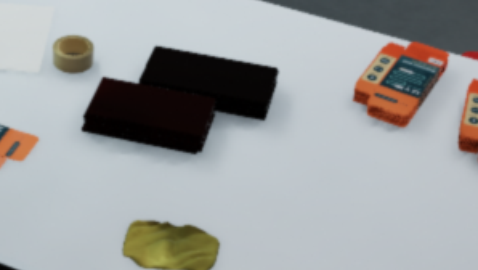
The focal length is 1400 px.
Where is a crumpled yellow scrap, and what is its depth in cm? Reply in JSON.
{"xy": [161, 248], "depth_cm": 293.5}
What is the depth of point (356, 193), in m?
3.115
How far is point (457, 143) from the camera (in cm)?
325.9
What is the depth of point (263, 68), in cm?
341.8
